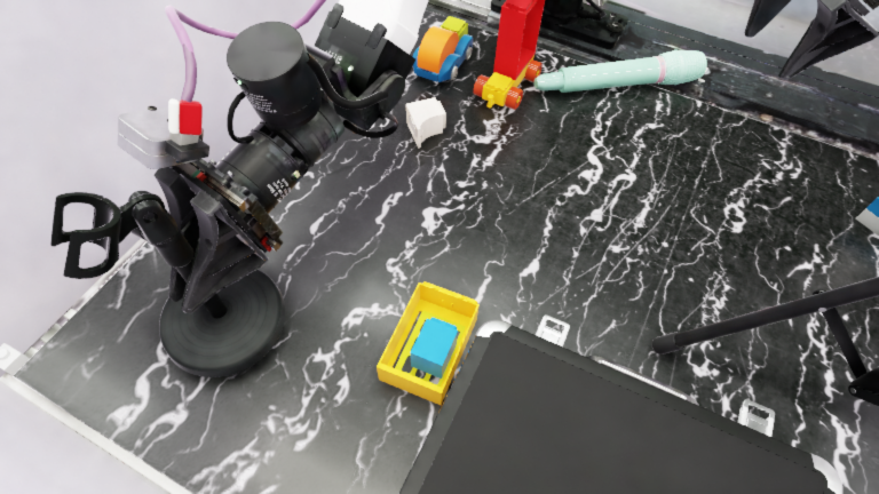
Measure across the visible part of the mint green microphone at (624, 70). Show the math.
Actual span ≈ 23.3 cm
Edge pixels: (536, 77), (707, 65)
Span in the image = √((707 - 536)² + (77 - 65)²) = 171 px
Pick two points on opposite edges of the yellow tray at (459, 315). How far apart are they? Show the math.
Actual span ≈ 10.3 cm
Edge pixels: (406, 391), (448, 290)
Span in the image = √((448 - 406)² + (391 - 290)²) = 109 px
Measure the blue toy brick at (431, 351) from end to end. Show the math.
Actual span ≈ 5.1 cm
Edge pixels: (423, 371), (445, 321)
Span in the image = √((445 - 423)² + (371 - 321)²) = 55 px
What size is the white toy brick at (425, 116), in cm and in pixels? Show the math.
Actual span ≈ 4.6 cm
Edge pixels: (418, 100), (433, 134)
Span in the image = √((433 - 418)² + (134 - 100)²) = 37 px
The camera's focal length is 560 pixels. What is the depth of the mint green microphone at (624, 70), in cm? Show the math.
Distance from the camera = focal length × actual span / span in the image = 560 × 23.3 / 171 = 76.3 cm
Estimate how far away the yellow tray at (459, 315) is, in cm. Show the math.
Distance from the camera = focal length × actual span / span in the image = 560 × 10.3 / 109 = 52.9 cm
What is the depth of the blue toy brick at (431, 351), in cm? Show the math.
Distance from the camera = focal length × actual span / span in the image = 560 × 5.1 / 55 = 51.9 cm
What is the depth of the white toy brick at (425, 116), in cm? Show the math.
Distance from the camera = focal length × actual span / span in the image = 560 × 4.6 / 37 = 69.6 cm
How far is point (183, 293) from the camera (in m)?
0.49
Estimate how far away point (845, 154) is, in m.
0.71
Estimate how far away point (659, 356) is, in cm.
55.3
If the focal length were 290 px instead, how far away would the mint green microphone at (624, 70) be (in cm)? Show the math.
Distance from the camera = focal length × actual span / span in the image = 290 × 23.3 / 171 = 39.5 cm
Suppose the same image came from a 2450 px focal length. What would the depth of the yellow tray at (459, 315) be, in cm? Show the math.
Distance from the camera = focal length × actual span / span in the image = 2450 × 10.3 / 109 = 231.5 cm
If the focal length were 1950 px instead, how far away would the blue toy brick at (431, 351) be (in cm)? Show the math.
Distance from the camera = focal length × actual span / span in the image = 1950 × 5.1 / 55 = 180.8 cm
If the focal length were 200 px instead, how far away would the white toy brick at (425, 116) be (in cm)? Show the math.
Distance from the camera = focal length × actual span / span in the image = 200 × 4.6 / 37 = 24.9 cm
